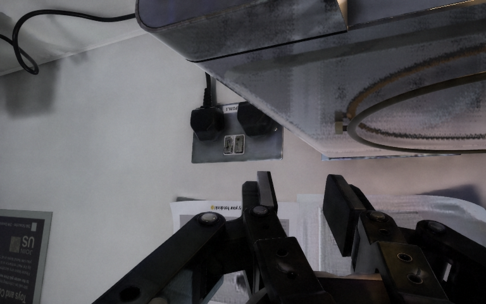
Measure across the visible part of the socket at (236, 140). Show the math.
True span ≈ 8.8 cm
Edges: (235, 102), (238, 162)
Span in pixels = √((238 - 235)² + (162 - 102)²) = 60 px
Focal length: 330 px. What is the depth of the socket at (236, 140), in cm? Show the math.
Depth = focal length × true span / span in pixels = 330 × 8.8 / 60 = 48.4 cm
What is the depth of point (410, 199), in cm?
35.6
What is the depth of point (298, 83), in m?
0.16
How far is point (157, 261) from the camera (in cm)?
9.3
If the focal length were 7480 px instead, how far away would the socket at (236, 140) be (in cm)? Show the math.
Depth = focal length × true span / span in pixels = 7480 × 8.8 / 60 = 1097.1 cm
